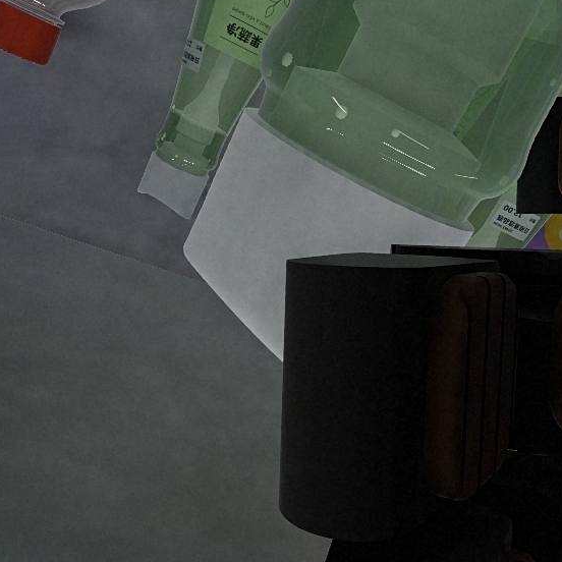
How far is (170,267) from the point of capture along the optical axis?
0.534 meters

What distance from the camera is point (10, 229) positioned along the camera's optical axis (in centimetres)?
41.9

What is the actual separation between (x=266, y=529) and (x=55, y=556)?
0.087 meters

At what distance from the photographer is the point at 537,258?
65mm

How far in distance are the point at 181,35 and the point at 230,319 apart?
0.210 metres

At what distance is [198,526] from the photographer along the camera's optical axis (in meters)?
0.240

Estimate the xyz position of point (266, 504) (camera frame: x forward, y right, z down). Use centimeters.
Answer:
(27.2, -0.6, 9.4)

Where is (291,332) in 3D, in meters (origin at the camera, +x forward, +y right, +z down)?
(0.047, 0.001, 0.004)

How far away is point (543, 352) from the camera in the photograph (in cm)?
6.4

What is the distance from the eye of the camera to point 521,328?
0.066 metres

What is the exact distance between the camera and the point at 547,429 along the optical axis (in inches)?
2.54

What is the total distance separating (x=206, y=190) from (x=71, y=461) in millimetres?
310

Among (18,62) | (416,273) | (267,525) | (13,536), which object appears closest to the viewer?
(416,273)

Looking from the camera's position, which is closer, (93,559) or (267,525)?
(93,559)

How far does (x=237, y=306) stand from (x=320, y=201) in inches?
0.80

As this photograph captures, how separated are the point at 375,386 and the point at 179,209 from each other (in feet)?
1.326

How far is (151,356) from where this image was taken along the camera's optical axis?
0.347 meters

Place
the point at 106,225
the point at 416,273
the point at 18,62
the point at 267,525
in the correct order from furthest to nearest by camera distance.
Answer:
the point at 106,225
the point at 18,62
the point at 267,525
the point at 416,273

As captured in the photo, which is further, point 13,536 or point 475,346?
point 13,536

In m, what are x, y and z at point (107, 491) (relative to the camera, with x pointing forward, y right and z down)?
(0.235, -0.063, 0.077)

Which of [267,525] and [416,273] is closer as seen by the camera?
[416,273]

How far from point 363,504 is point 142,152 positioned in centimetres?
47.2

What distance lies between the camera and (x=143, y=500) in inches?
9.43
